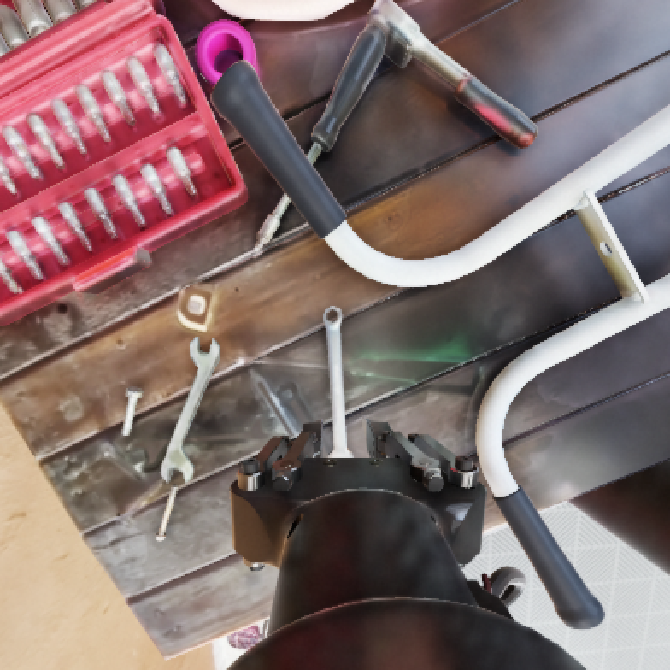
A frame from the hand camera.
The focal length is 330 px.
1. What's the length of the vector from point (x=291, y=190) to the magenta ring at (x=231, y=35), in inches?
4.8 inches
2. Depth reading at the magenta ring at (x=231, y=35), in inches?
10.6 inches
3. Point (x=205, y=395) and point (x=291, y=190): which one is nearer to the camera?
point (x=291, y=190)
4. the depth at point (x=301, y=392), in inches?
11.2 inches
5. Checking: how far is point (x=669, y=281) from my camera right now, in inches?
9.6 inches
